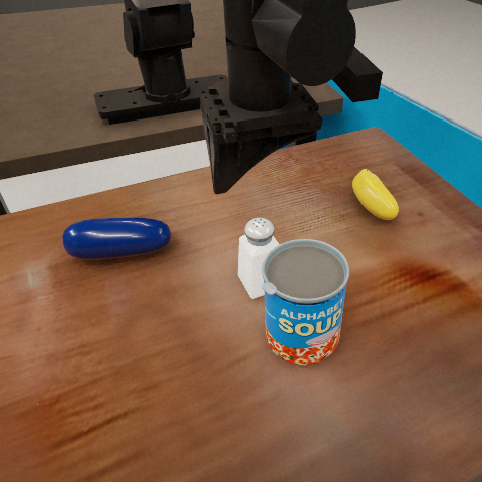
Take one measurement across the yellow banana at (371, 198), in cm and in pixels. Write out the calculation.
Actual span ~ 3.2 cm
Edges: (363, 205), (386, 187)
Span in pixels = sqrt((386 - 363)**2 + (205 - 187)**2) = 29 px
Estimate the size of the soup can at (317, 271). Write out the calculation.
Actual span ~ 6.7 cm
Edges: (262, 271), (349, 271)
Span in pixels = 349 - 262 = 87 px
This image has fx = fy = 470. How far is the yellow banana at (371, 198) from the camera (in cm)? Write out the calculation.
Depth = focal length * actual span / span in pixels = 470 * 3.2 / 29 = 51.9 cm
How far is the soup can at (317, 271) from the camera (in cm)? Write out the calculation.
Depth = focal length * actual span / span in pixels = 470 * 6.7 / 87 = 36.2 cm
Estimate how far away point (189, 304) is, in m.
0.442
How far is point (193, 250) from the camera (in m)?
0.498
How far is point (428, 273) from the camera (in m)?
0.481
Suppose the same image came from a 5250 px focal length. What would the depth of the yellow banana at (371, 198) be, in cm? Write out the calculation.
Depth = focal length * actual span / span in pixels = 5250 * 3.2 / 29 = 579.3 cm
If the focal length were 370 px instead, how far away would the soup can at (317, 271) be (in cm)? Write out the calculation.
Depth = focal length * actual span / span in pixels = 370 * 6.7 / 87 = 28.5 cm
